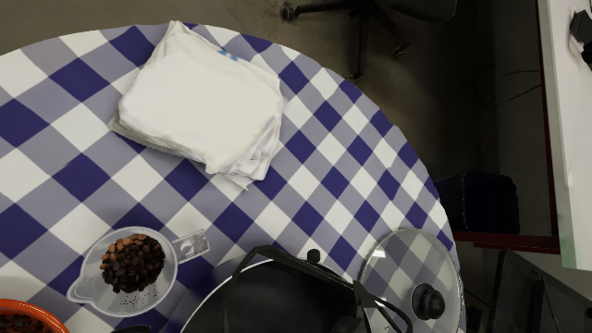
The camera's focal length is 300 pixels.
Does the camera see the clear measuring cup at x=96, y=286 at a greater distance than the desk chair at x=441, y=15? No.
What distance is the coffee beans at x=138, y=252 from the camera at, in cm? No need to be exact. Approximately 34 centimetres.
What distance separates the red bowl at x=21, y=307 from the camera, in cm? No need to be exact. Approximately 27 centimetres.
